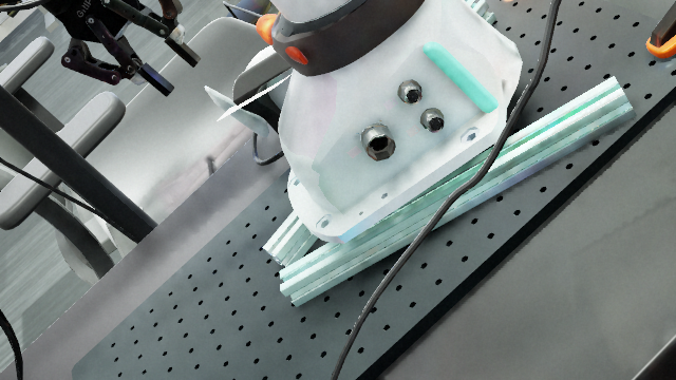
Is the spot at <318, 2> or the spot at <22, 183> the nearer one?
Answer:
The spot at <318, 2>
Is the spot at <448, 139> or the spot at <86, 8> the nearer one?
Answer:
The spot at <448, 139>
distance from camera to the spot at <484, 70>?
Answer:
Approximately 26.6 in
